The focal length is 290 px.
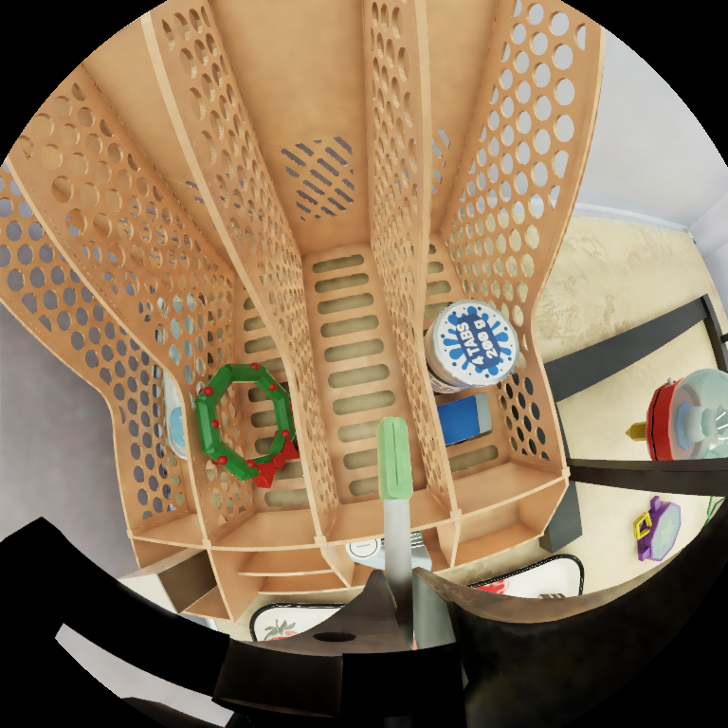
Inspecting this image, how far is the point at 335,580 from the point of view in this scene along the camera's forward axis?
0.611 ft

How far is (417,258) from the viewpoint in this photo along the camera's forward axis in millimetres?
130

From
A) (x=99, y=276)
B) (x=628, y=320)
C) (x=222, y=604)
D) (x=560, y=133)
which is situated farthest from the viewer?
(x=628, y=320)

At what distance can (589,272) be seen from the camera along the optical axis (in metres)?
0.282

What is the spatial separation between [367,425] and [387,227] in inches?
6.46

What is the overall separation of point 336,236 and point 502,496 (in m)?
0.271

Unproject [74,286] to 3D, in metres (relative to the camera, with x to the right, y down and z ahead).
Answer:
(-0.215, -0.057, 0.128)

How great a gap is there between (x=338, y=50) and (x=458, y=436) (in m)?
0.280

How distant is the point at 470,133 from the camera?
0.157m

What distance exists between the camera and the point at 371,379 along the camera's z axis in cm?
25.8

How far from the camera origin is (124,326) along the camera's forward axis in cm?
11.4

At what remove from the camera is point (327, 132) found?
152 mm

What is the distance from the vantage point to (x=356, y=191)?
21.6 centimetres

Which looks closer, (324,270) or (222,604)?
(222,604)

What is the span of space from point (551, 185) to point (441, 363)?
0.410 feet

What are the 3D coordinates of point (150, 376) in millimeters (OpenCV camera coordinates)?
(-205, 12, 220)

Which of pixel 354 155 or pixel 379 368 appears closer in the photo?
pixel 354 155
